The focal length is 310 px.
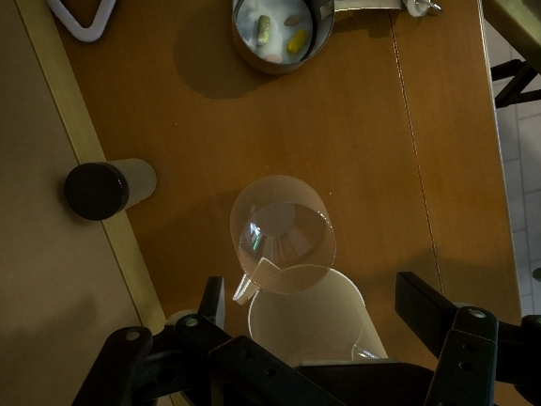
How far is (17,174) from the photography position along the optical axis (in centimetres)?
19.4

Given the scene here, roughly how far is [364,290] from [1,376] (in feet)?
1.019

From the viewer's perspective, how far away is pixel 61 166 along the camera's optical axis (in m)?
0.237

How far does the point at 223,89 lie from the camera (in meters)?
0.296

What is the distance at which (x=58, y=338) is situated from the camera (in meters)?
0.194

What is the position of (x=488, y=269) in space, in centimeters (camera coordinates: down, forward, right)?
(7.2, 34.9, 23.6)

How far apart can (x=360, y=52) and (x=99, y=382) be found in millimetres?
318

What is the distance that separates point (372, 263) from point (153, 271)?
0.237m

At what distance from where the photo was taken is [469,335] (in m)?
0.092

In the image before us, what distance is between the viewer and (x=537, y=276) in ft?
4.190

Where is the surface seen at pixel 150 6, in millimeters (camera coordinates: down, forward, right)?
(-182, 278, -111)

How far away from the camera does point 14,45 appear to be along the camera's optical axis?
22.1 centimetres

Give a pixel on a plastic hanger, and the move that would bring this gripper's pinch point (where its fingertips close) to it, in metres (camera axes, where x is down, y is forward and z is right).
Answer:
(105, 9), offset (-0.217, 0.104, -0.168)

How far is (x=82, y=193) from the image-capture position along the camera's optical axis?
221mm

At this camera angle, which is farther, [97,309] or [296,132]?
[296,132]

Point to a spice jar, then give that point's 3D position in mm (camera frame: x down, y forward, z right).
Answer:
[147, 181], at (-20, 280, -115)

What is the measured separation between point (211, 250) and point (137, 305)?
89mm

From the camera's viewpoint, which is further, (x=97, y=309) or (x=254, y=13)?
(x=254, y=13)

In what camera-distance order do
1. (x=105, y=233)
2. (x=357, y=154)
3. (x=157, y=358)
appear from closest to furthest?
(x=157, y=358)
(x=105, y=233)
(x=357, y=154)

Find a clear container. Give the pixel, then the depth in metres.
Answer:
(280,228), 0.319 metres
